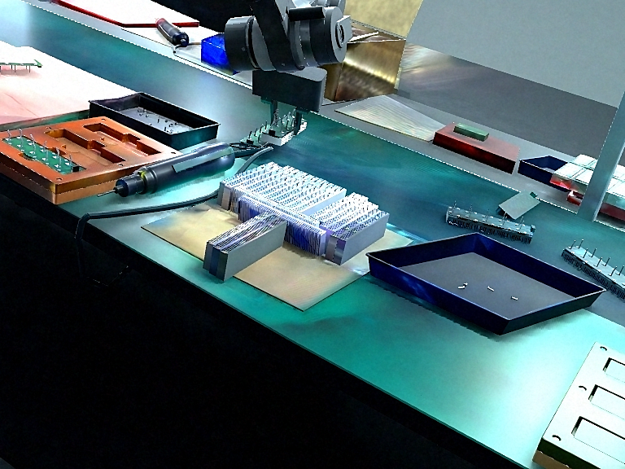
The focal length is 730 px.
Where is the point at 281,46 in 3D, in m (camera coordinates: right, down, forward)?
(-0.042, -0.251, 0.970)

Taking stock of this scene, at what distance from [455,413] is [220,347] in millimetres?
1382

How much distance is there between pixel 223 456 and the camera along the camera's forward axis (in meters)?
1.78

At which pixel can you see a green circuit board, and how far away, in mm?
(281,130), 1472 mm

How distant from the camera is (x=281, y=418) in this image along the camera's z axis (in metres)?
1.95

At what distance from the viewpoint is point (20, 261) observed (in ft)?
7.80

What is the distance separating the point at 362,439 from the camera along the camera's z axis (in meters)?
1.93

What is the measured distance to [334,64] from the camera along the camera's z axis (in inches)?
78.13

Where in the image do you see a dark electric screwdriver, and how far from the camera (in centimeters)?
[190, 170], 129.0 centimeters

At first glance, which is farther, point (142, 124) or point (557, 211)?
point (557, 211)

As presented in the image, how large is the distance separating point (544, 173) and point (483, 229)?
42.9 cm

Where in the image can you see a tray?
[479, 265]

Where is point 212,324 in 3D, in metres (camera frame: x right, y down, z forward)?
(-0.312, 0.281, 2.274)

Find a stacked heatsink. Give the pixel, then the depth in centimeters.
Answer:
(335,219), 119.9 centimeters

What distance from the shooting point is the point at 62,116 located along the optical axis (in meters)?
1.48

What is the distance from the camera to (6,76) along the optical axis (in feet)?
5.26

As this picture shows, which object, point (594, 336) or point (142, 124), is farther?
point (142, 124)

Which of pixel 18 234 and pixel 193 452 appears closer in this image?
pixel 193 452

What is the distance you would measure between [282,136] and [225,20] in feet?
6.45

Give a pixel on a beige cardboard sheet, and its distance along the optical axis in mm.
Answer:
[305,283], 1076 mm

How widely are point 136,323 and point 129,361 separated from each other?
0.624 feet

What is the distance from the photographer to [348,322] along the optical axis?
1.01 meters
